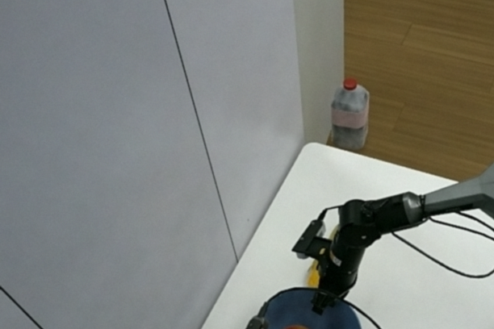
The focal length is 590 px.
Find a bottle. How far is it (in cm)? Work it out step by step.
Location: (350, 94)
Endpoints: (330, 114), (367, 114)
Span in the image = 367 − 330 = 37 px
Actual span ≈ 15.1 cm
Depth = focal length × actual span / span in the image = 590 × 15.1 / 37 = 240.8 cm
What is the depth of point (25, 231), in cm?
66.9
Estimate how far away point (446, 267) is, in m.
0.868
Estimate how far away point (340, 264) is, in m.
0.980
